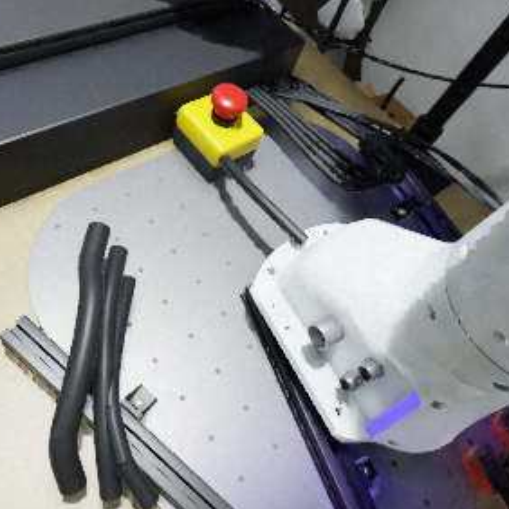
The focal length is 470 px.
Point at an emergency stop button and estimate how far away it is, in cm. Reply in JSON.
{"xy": [231, 134], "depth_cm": 49.2}
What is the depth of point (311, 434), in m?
0.39
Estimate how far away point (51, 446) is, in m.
0.32
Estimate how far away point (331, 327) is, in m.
0.35
